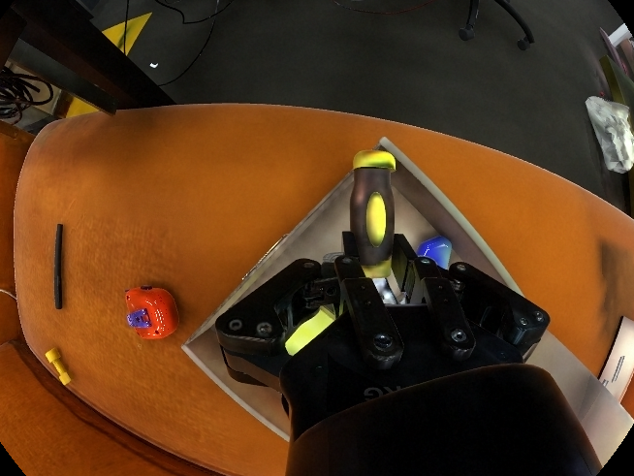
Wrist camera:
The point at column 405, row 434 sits 3.0 centimetres from the camera.
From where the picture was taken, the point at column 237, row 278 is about 24.4 centimetres away.
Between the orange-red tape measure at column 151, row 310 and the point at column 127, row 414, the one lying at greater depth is the point at column 127, row 414.
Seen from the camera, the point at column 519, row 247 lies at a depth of 22.8 centimetres.
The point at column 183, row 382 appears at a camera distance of 25.0 centimetres.
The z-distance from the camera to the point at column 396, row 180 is 21.5 centimetres.
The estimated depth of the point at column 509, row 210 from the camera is 23.6 centimetres.
